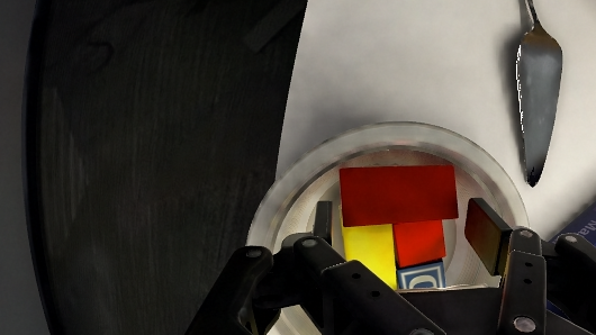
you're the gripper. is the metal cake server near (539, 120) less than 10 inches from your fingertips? yes
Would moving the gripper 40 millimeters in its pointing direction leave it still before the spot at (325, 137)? yes
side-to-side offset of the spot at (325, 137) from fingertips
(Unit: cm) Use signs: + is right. -4
